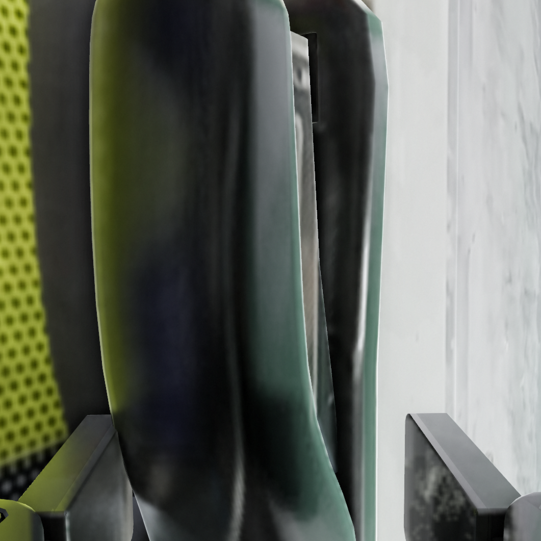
Input: camera to the black stapler seen at (269, 172) distance pls
In m, please. No need to be exact. Format: JSON
Output: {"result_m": 0.09}
Input: Of the two, pixel (535, 521) and pixel (109, 182), which one is farther back? Format: JSON
Output: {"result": "pixel (109, 182)"}
Input: Give me the direct distance from pixel (285, 125) to pixel (444, 466). In m, please. No need to be exact. Format: JSON
Output: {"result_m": 0.05}
Input: Is pixel (444, 466) less than 0.06 m away from where the picture was taken? Format: JSON
Output: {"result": false}
Input: i need the depth for pixel (285, 125)
In m, please. No need to be exact. Format: JSON
Output: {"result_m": 0.10}
Input: how far the black stapler seen at (269, 172) from pixel (447, 516)
In m, please. No need to be exact. Format: JSON
Output: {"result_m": 0.05}
Input: At what distance from the camera does pixel (120, 177) appear? In m, please. No need to be exact. Format: JSON
Output: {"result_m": 0.10}
Input: From this vantage point, how far off is pixel (235, 70)? In m, please. No need to be exact. Format: JSON
Output: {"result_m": 0.09}
